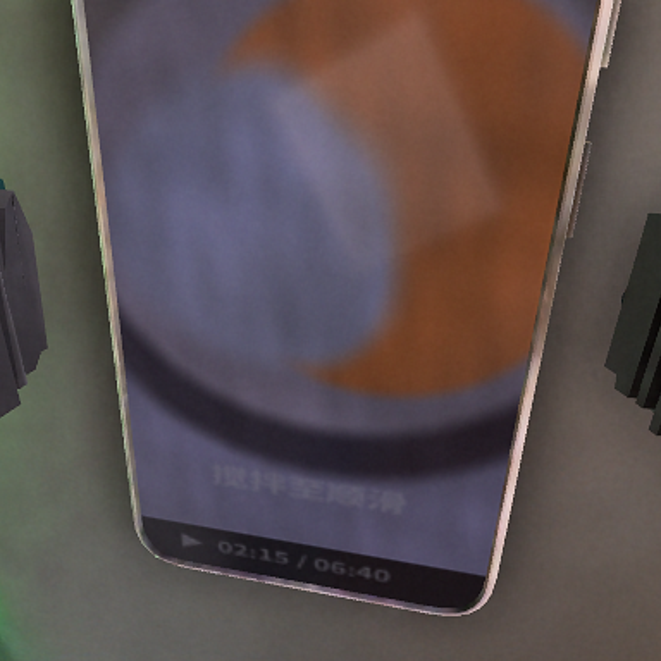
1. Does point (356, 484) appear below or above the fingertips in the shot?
Below
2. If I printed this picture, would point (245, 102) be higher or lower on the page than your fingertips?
Higher
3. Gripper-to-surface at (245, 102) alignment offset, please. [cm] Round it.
left 1, then up 2
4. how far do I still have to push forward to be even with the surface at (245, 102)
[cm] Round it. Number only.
2
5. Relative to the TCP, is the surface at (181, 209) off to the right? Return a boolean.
False
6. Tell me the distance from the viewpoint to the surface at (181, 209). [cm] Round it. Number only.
10
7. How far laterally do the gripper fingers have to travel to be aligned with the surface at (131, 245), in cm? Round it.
left 4
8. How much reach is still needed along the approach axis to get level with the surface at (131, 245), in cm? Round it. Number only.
2
